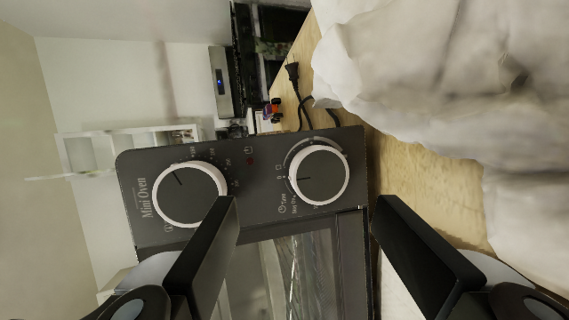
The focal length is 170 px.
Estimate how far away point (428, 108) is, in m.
0.078
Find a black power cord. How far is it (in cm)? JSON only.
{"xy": [292, 66], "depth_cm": 29.0}
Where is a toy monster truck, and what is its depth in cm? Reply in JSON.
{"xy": [276, 116], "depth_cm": 42.5}
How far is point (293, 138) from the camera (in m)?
0.127
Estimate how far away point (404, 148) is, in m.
0.128
